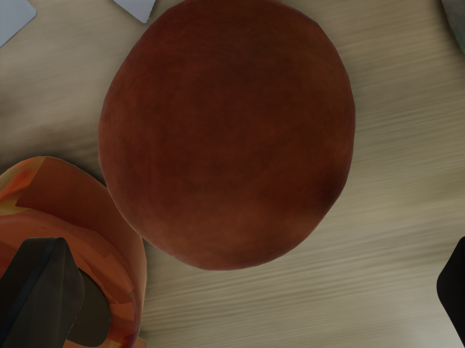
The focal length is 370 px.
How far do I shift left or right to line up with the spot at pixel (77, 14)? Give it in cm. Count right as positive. -5.8
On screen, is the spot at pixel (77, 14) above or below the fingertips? Above
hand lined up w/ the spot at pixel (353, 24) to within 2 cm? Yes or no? No
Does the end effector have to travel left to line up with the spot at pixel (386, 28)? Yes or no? No
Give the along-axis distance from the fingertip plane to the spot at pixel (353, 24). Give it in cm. 6.6
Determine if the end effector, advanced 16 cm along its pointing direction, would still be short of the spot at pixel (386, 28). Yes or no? No
